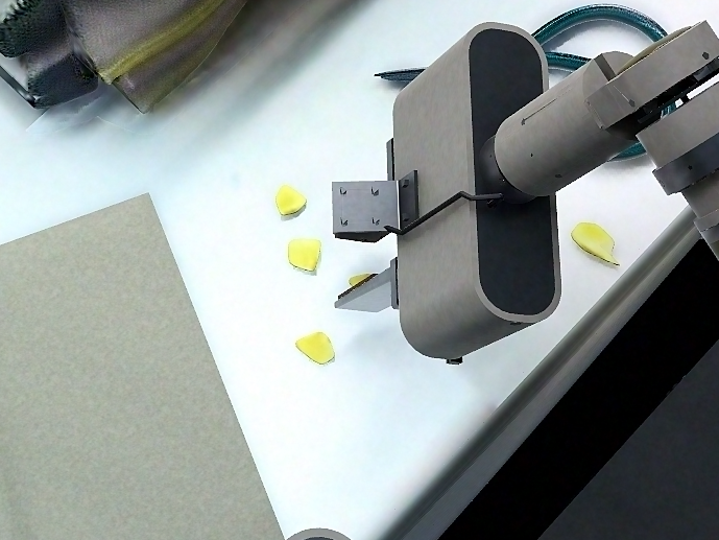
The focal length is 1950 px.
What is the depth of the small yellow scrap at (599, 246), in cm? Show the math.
Real span ≈ 3.3 cm
Opposite edges: (578, 224), (618, 265)
Apparent span = √((618 - 578)² + (265 - 224)²) = 57 px
Distance from the camera = focal length × real span / apparent span = 1950 × 3.3 / 57 = 112.9 cm
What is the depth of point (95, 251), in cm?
111.2
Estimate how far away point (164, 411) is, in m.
1.082
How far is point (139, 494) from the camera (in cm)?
106.7
